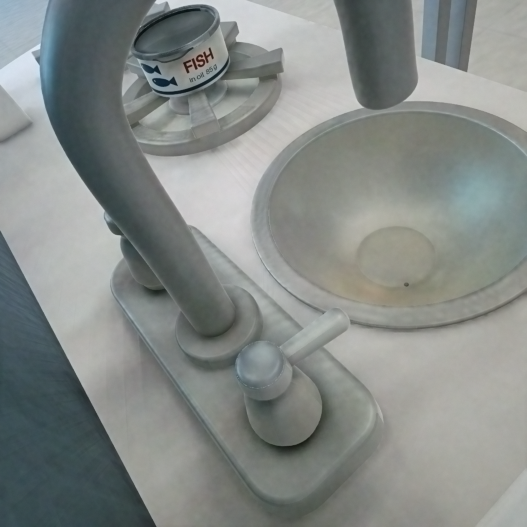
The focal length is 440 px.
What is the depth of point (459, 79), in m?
0.286
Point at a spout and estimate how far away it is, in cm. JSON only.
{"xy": [68, 46], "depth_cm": 9.3}
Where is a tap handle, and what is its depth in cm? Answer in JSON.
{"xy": [294, 395], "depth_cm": 14.3}
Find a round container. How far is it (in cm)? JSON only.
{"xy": [175, 59], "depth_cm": 28.3}
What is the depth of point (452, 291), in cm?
25.1
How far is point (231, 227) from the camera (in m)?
0.255
